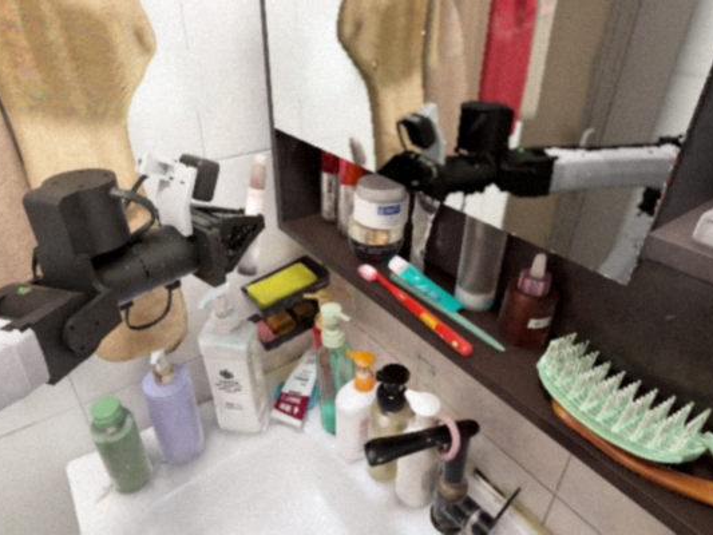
Query: Tell me how far it is between the black faucet at x=456, y=499 and the green bottle at x=130, y=464.
Result: That's roughly 46.7 cm.
Query: How far off is the green bottle at x=130, y=464 from whoever took this picture?
Result: About 66.3 cm from the camera.
Query: How much distance separates the camera from the black faucet at x=456, y=499?
Result: 61.1 cm or so.
